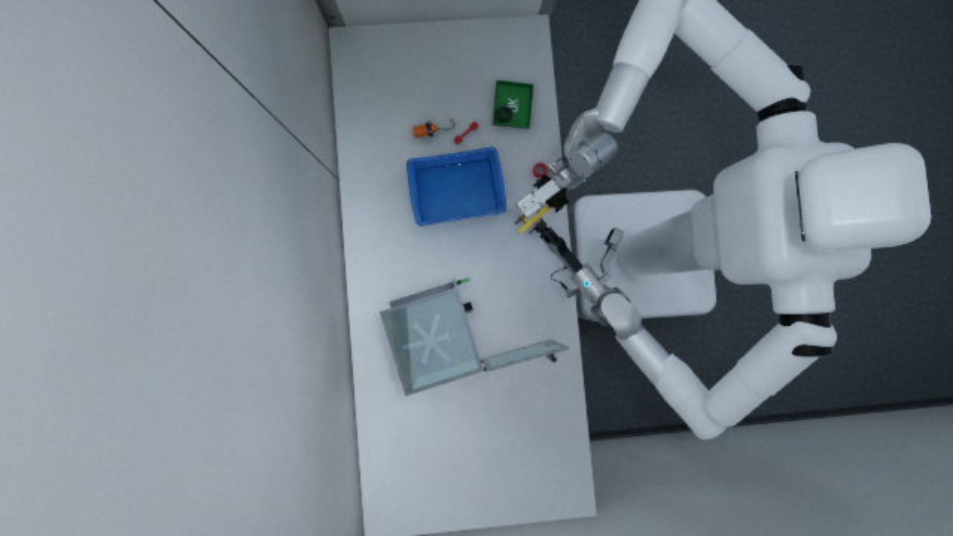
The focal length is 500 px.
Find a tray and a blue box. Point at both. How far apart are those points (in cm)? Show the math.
Tray: at (517, 93), depth ≈ 140.4 cm
Blue box: at (437, 194), depth ≈ 137.8 cm
Difference across the image ≈ 36.3 cm
Depth difference = 140.4 - 137.8 = 2.6 cm
Straight-line distance = √(difference across the image² + depth difference²) = √(36.3² + 2.6²) = 36.4 cm
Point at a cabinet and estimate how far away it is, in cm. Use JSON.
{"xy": [450, 352], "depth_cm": 110.6}
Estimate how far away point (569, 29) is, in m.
2.195
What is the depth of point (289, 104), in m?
1.001
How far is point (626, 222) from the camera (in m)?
1.900
